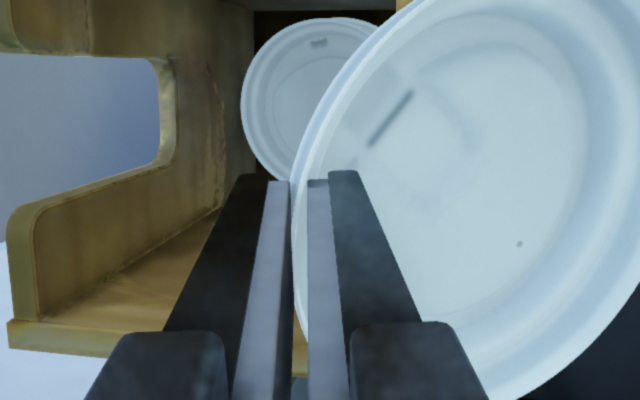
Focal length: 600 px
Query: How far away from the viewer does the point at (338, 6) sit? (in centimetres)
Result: Around 31.3 cm.
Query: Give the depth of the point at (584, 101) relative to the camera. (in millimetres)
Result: Maybe 120 mm.
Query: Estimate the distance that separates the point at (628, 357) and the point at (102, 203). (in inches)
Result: Estimated: 57.9 in.
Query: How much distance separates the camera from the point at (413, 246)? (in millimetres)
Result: I'd estimate 112 mm.
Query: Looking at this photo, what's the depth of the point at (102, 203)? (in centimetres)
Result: Depth: 19.9 cm.
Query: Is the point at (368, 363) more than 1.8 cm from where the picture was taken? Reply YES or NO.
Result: YES.
